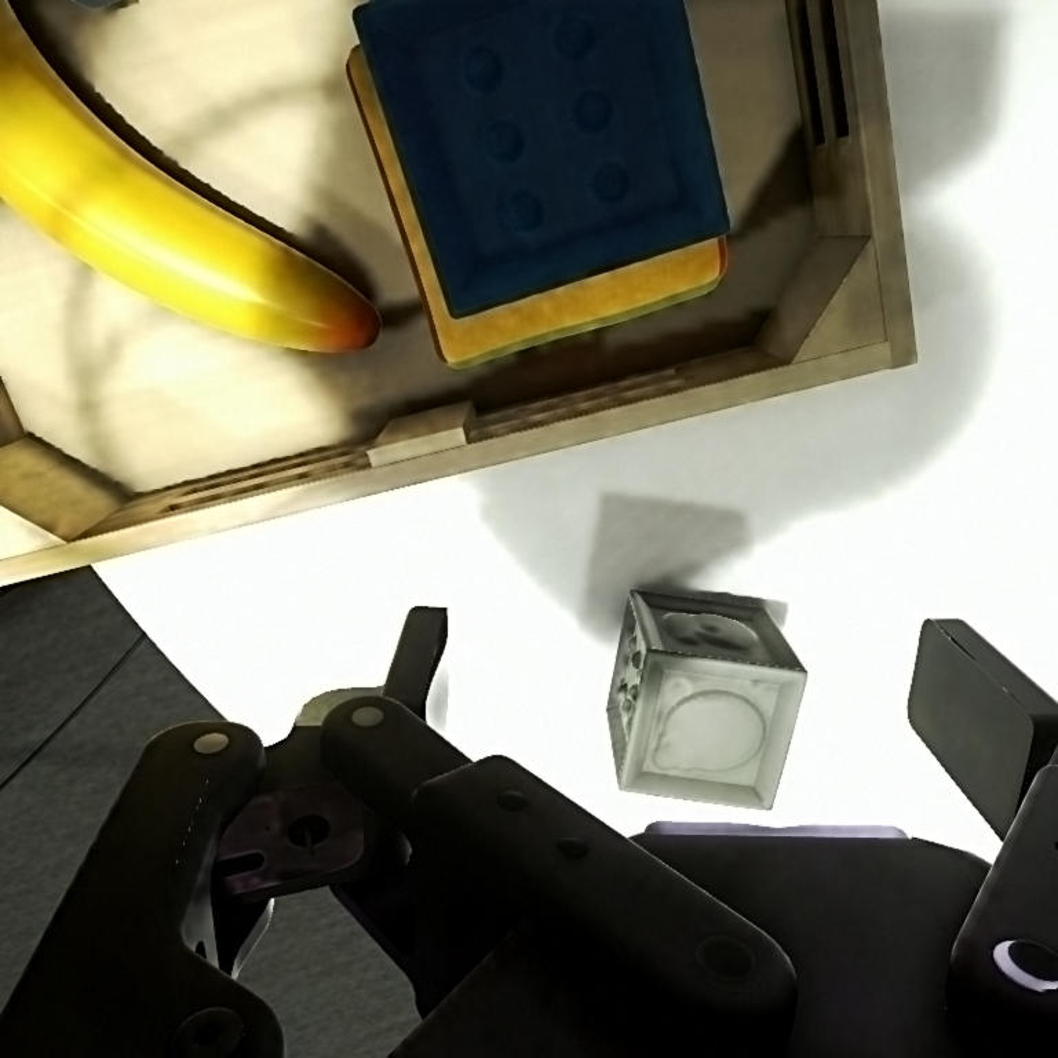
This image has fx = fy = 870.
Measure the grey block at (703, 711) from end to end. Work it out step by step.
Real span ≈ 7.6 cm
Opposite edges: (691, 801), (720, 600)
Span in the image = √((720 − 691)² + (801 − 600)²) = 203 px
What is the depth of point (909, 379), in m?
0.31
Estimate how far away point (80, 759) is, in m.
1.21
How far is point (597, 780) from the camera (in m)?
0.36
